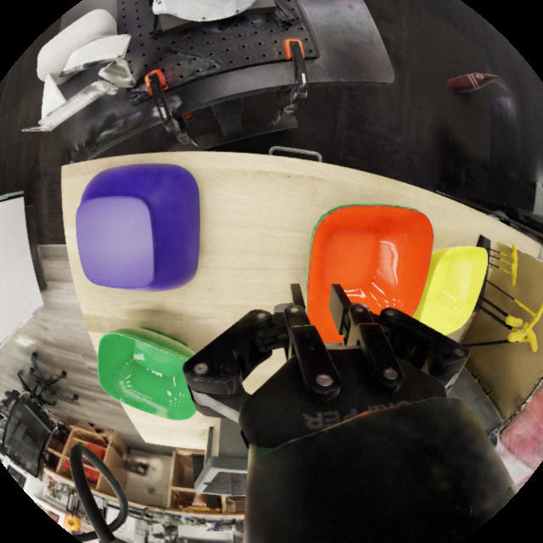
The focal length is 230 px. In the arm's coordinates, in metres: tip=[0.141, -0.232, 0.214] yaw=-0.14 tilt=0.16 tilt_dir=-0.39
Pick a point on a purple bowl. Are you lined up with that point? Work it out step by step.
Purple bowl: at (149, 250)
Where the gripper would land: (276, 237)
Gap right in the picture ≈ -0.160 m
Gap up in the picture ≈ 0.015 m (measured in the arm's xy plane; from this camera angle, the point appears below the landing spot)
Picture right, in the arm's axes = (cos(yaw), sin(yaw)) = (cos(-0.14), sin(-0.14)) = (0.990, -0.140)
Picture up, in the arm's axes = (-sin(yaw), cos(yaw)) = (0.140, 0.990)
Move = gap right × picture right + gap up × picture up = -0.160 × (0.990, -0.140) + 0.015 × (0.140, 0.990) = (-0.156, 0.037) m
New position = tip + move = (0.141, -0.232) + (-0.156, 0.037) = (-0.015, -0.195) m
Distance to move = √((-0.156)² + 0.037²) = 0.160 m
Lined up (within 0.02 m)? 0.160 ≥ 0.02, so no
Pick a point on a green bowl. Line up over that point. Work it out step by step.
Green bowl: at (128, 368)
Where the gripper would land: (276, 237)
Gap right in the picture ≈ -0.305 m
Gap up in the picture ≈ -0.242 m
Picture right, in the arm's axes = (cos(yaw), sin(yaw)) = (cos(-0.14), sin(-0.14)) = (0.990, -0.140)
Picture up, in the arm's axes = (-sin(yaw), cos(yaw)) = (0.140, 0.990)
Move = gap right × picture right + gap up × picture up = -0.305 × (0.990, -0.140) + (-0.242) × (0.140, 0.990) = (-0.336, -0.197) m
New position = tip + move = (0.141, -0.232) + (-0.336, -0.197) = (-0.195, -0.429) m
Distance to move = √((-0.336)² + (-0.197)²) = 0.389 m
Lined up before moving (within 0.02 m)? 0.389 ≥ 0.02, so no
